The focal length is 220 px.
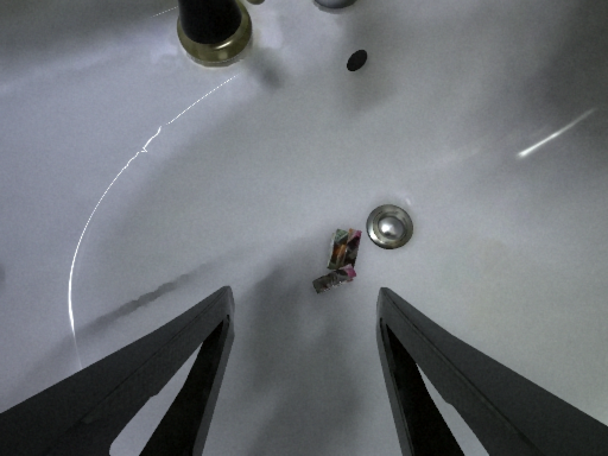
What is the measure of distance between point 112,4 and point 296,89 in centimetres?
15.9

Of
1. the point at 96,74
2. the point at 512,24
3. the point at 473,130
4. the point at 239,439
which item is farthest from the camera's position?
the point at 473,130

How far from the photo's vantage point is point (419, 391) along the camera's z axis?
72mm

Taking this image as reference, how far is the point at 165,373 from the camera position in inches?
2.08

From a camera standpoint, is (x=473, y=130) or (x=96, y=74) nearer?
(x=96, y=74)

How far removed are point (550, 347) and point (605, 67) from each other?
0.295m

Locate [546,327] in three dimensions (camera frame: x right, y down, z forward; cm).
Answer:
(20.7, 8.5, 18.5)

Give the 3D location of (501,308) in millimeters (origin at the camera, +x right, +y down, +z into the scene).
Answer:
(195, 79, 213)

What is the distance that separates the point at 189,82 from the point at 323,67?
0.121 metres

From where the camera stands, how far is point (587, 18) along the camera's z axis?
214mm

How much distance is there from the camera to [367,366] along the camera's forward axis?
206mm

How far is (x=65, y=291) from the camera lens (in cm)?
15.4

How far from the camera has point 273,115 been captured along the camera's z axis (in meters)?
0.218

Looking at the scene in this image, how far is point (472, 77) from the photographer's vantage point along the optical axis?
10.09 inches

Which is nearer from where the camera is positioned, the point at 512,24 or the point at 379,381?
the point at 379,381

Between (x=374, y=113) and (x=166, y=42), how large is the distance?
0.715 ft

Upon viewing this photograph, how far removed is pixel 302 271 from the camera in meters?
0.276
